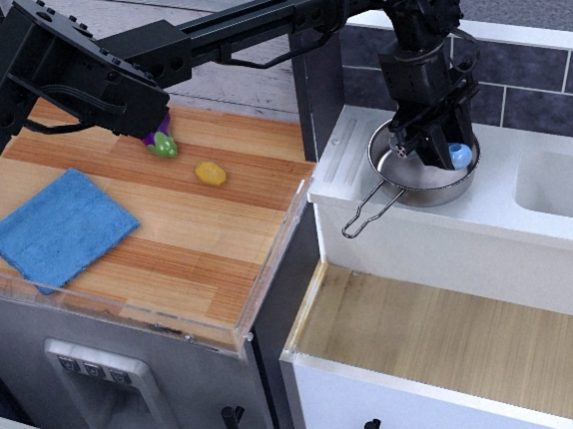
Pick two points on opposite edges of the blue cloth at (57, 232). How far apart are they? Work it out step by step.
Physical size ≈ 10.4 cm
Edge pixels: (14, 267), (106, 194)
Size in the image = √((106 - 14)² + (267 - 194)²) = 117 px
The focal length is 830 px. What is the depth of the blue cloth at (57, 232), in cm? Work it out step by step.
Depth = focal length × physical size / size in the image = 830 × 10.4 / 117 = 73.8 cm
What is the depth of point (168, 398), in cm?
82.2
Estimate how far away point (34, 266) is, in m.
0.712
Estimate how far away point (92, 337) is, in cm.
77.4
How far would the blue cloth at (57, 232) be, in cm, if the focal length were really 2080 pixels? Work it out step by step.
Depth = focal length × physical size / size in the image = 2080 × 10.4 / 117 = 184.9 cm
